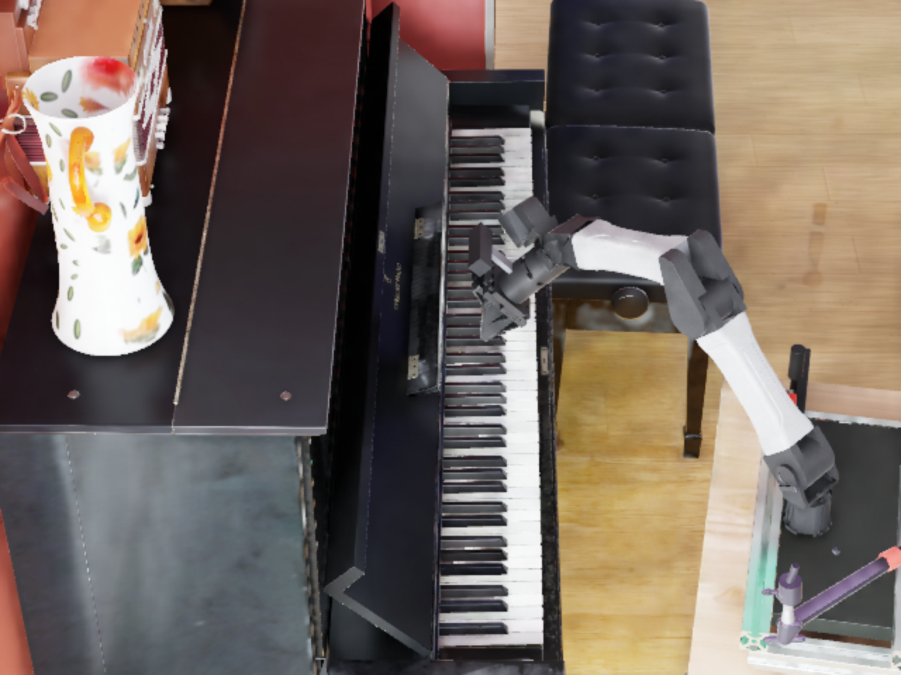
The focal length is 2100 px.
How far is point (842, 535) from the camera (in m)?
3.00
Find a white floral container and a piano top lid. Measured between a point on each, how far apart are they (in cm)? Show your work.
White floral container: at (97, 191), depth ≈ 236.4 cm
Piano top lid: at (292, 200), depth ≈ 272.4 cm
Gap across the image ≈ 19.2 cm
Depth gap = 272.4 − 236.4 = 36.0 cm
Distance = √(gap across the image² + depth gap²) = √(19.2² + 36.0²) = 40.8 cm
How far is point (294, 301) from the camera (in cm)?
256.7
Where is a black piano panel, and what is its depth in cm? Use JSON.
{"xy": [401, 339], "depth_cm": 317.7}
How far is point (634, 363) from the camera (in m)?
4.46
